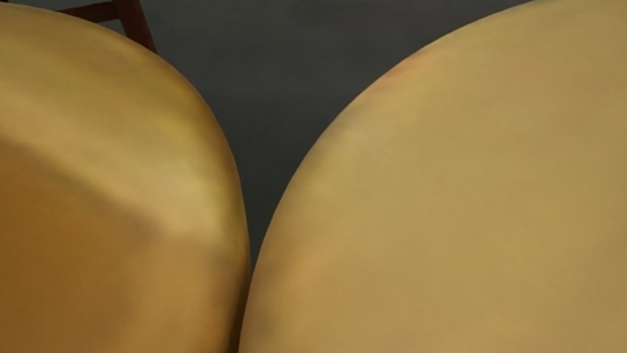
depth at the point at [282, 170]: 1346 mm
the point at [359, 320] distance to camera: 120 mm
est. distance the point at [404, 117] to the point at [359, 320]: 69 mm
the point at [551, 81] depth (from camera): 185 mm
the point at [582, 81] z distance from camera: 184 mm
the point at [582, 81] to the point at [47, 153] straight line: 144 mm
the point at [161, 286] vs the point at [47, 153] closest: The point at [161, 286]
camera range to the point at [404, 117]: 174 mm
